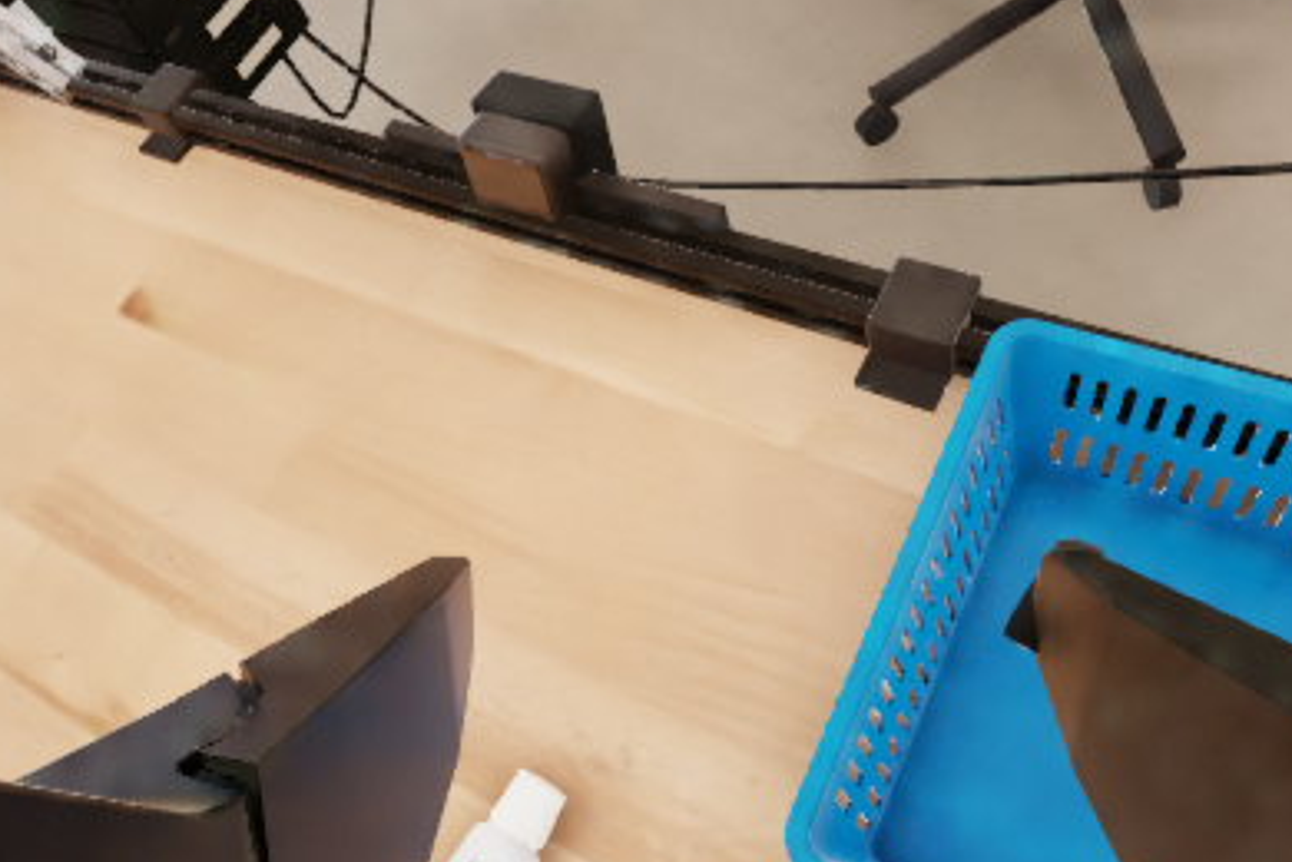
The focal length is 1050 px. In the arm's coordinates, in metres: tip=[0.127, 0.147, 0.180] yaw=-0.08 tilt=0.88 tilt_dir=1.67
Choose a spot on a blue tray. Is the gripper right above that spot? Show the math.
Blue tray: at (969, 764)
Going straight down, the gripper lands at: (853, 839)
Offset right in the image: about 0.031 m
Offset up in the image: about 0.021 m
Image right, in the arm's axes = (cos(yaw), sin(yaw)) = (cos(-0.08), sin(-0.08)) = (0.997, -0.080)
Image up, in the arm's axes = (-sin(yaw), cos(yaw)) = (0.080, 0.997)
Move = offset right * image right + offset up * image up = 0.031 * (0.997, -0.080) + 0.021 * (0.080, 0.997) = (0.033, 0.018) m
Target = tip + move = (0.127, 0.147) + (0.033, 0.018) = (0.160, 0.165) m
Length of the move = sqrt(0.033^2 + 0.018^2) = 0.038 m
Lined up (within 0.02 m)? 0.038 >= 0.02, so no
